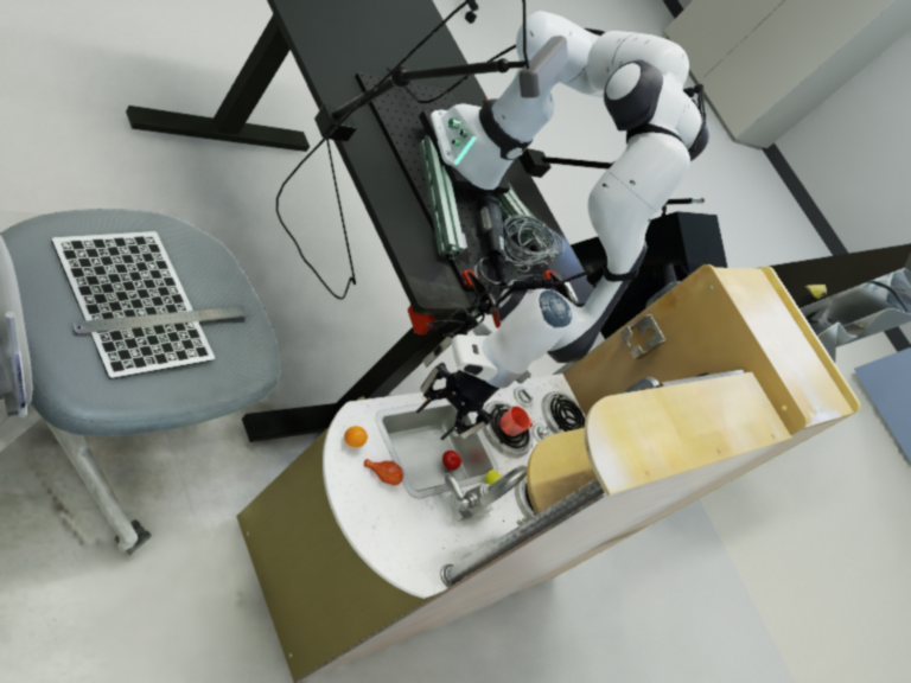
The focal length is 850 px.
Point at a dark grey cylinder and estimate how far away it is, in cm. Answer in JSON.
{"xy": [489, 223], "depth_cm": 185.6}
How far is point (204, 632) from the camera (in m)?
1.78
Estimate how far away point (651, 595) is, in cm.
269.0
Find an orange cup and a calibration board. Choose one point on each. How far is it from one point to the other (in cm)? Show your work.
Orange cup: at (514, 423), depth ≈ 175.5 cm
Calibration board: at (134, 272), depth ≈ 159.3 cm
Difference in the image plane ≈ 78.0 cm
Depth difference = 175.5 - 159.3 = 16.2 cm
Straight-line distance = √(difference in the image plane² + depth difference²) = √(78.0² + 16.2²) = 79.7 cm
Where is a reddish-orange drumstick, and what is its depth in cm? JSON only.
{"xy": [388, 472], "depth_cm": 152.5}
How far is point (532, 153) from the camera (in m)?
2.18
